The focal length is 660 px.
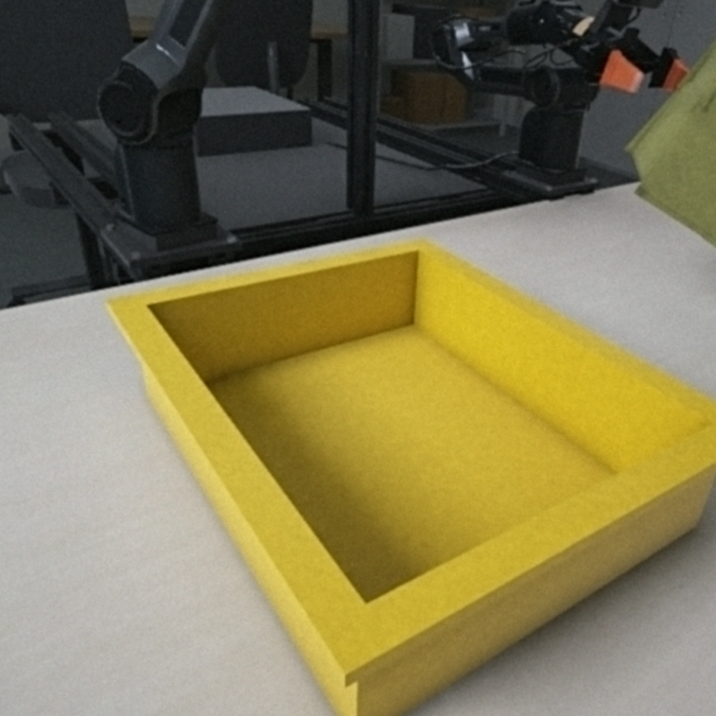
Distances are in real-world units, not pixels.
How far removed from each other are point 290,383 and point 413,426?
11.1 cm

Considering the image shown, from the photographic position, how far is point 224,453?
34.1cm

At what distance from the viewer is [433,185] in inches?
43.14

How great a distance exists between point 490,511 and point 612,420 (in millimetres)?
108

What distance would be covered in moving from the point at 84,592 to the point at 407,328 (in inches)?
13.91

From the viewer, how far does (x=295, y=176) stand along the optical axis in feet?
3.64

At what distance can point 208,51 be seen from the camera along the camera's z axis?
66.3cm

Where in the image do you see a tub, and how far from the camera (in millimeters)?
[393,552], 384 millimeters

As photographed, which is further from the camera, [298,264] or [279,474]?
[298,264]

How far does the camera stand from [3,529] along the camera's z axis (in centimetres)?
40.8

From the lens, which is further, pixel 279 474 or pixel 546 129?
pixel 546 129

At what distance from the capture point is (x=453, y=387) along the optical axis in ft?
1.75

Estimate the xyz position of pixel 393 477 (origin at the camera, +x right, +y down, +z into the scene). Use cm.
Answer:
(2.5, 8.0, 44.0)

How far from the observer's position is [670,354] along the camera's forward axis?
59.5cm

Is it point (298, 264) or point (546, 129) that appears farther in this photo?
point (546, 129)

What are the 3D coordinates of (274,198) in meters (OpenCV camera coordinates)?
(-0.122, -0.241, 1.006)

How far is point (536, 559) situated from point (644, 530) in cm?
11.9

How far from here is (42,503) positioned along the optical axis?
42.6cm
